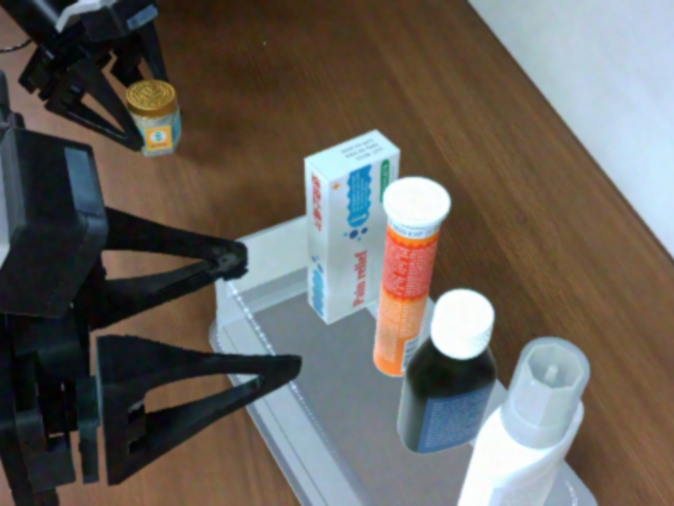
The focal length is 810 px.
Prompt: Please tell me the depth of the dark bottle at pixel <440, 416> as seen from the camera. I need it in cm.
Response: 43.3

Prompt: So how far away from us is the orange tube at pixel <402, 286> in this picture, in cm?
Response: 44.1

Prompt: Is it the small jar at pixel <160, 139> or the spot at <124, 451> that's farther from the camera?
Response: small jar at pixel <160, 139>

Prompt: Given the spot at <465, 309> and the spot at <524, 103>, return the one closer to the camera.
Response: spot at <465, 309>

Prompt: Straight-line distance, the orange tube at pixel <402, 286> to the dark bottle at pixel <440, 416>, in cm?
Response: 7.3

